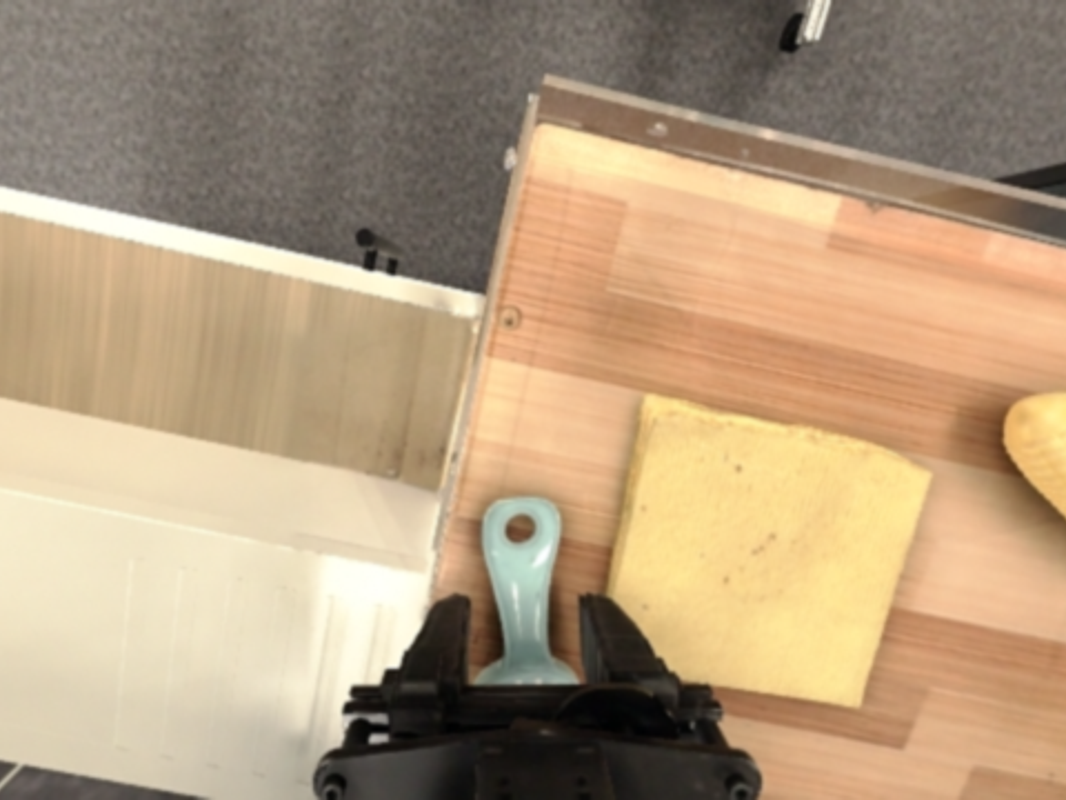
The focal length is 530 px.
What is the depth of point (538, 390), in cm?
19.1
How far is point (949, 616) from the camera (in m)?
0.207
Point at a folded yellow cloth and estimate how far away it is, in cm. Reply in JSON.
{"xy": [778, 550], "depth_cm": 19.5}
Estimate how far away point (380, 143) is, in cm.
73.4
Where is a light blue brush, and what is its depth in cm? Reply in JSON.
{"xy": [525, 636], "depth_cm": 19.5}
